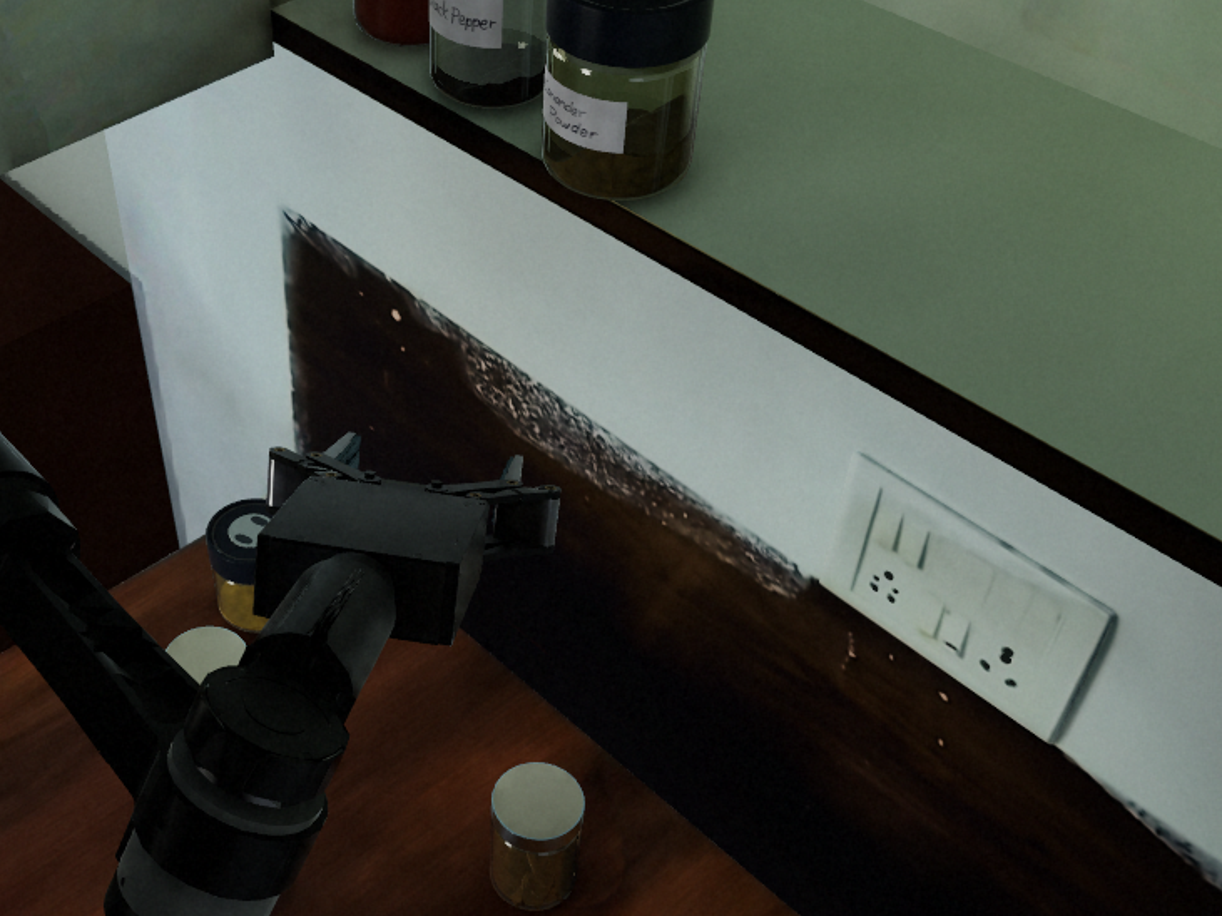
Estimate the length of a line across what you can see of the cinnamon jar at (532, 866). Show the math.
True size ≈ 7.2 cm
Endpoints: (490, 864), (576, 870)
Size in the image = √((576 − 490)² + (870 − 864)²) = 86 px
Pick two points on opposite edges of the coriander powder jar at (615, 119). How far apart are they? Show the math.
True size ≈ 8.0 cm
Endpoints: (543, 116), (697, 124)
Size in the image = √((697 − 543)² + (124 − 116)²) = 154 px
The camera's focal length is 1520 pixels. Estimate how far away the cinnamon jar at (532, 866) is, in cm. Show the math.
Distance = focal length × true size ÷ size in the image = 1520 × 7.2 ÷ 86 = 127.3 cm
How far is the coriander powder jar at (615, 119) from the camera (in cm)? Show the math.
Distance = focal length × true size ÷ size in the image = 1520 × 8.0 ÷ 154 = 79.0 cm
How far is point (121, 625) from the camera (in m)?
0.62
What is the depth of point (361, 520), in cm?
71.0
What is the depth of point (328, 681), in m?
0.58
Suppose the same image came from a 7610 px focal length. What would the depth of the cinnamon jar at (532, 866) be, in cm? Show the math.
Distance = focal length × true size ÷ size in the image = 7610 × 7.2 ÷ 86 = 637.1 cm
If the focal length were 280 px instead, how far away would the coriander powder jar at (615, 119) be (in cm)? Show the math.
Distance = focal length × true size ÷ size in the image = 280 × 8.0 ÷ 154 = 14.5 cm
